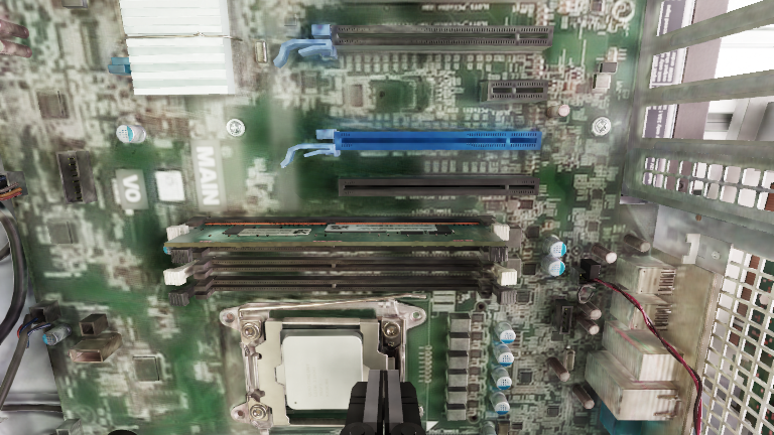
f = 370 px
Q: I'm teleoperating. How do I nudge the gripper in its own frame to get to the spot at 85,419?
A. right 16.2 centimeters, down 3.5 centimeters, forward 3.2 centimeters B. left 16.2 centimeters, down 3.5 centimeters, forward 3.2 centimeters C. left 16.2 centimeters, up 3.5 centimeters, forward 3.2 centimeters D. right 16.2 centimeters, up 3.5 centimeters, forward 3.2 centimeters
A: B
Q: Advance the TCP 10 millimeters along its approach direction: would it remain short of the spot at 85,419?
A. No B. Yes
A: B
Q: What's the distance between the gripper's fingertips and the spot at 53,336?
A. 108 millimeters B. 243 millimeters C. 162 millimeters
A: C
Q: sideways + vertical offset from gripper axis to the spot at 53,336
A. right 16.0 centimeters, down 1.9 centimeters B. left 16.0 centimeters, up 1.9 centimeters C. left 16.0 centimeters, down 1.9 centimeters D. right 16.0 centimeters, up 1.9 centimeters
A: B
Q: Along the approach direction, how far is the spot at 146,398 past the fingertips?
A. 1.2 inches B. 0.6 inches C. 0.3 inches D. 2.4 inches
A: A
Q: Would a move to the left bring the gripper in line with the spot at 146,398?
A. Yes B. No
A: A
